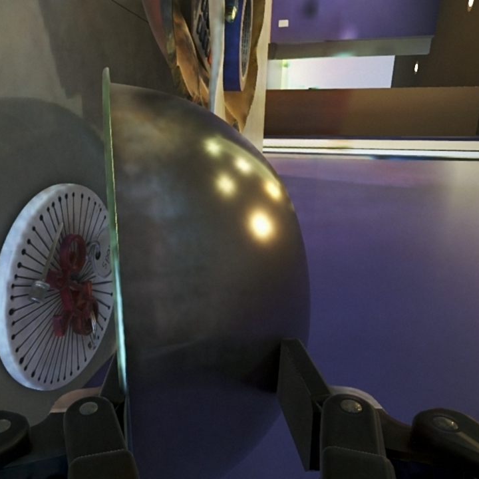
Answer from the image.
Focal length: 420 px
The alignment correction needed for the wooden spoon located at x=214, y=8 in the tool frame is 9 millimeters right and 160 millimeters up.
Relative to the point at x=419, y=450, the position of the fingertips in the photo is higher.
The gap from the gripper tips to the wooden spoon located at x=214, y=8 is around 215 millimeters.
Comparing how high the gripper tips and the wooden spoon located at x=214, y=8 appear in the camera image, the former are lower.
